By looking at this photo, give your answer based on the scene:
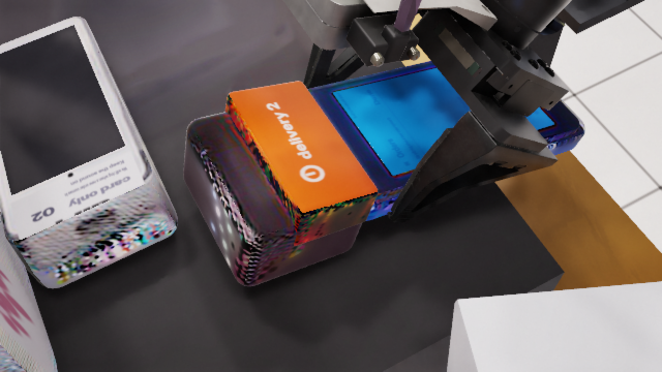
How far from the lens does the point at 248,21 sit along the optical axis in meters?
0.455

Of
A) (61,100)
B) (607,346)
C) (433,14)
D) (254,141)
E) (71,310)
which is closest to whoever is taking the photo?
(607,346)

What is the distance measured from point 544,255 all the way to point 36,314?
26.3 cm

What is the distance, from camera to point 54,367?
0.326m

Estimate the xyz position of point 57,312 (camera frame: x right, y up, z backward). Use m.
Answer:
(-0.144, -0.067, -0.355)

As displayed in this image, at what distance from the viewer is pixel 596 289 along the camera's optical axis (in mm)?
293

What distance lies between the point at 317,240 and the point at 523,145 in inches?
4.20

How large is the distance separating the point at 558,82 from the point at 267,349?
19.2cm

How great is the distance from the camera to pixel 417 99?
1.242 ft

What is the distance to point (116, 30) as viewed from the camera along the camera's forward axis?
0.458m

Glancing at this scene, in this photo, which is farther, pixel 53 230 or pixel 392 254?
pixel 392 254

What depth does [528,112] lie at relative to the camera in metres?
0.315

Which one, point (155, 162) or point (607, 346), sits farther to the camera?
point (155, 162)

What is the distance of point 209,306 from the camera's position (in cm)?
35.2

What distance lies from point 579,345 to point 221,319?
0.174m

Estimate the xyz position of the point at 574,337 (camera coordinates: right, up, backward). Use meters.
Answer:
(0.101, -0.063, -0.278)

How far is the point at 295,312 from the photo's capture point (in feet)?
1.140

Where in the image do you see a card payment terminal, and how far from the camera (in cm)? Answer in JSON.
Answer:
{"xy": [62, 179], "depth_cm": 34.4}
